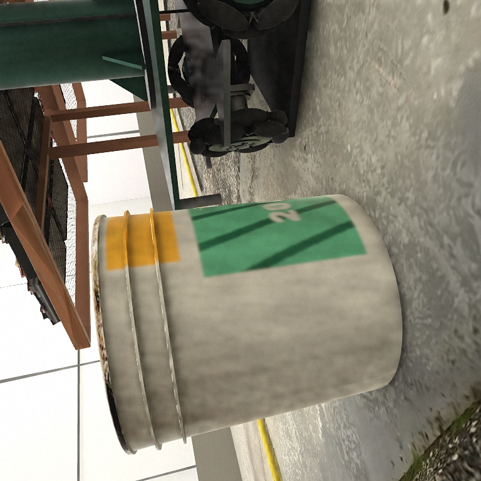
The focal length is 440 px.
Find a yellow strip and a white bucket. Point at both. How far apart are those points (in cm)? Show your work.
Yellow strip: at (270, 460), depth ≈ 163.7 cm
White bucket: at (252, 344), depth ≈ 50.9 cm
Gap across the image ≈ 70.9 cm
Depth gap = 163.7 - 50.9 = 112.8 cm
Total distance = √(gap across the image² + depth gap²) = √(70.9² + 112.8²) = 133.2 cm
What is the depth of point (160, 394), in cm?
49.6
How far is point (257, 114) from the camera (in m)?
0.728
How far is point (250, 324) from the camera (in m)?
0.508
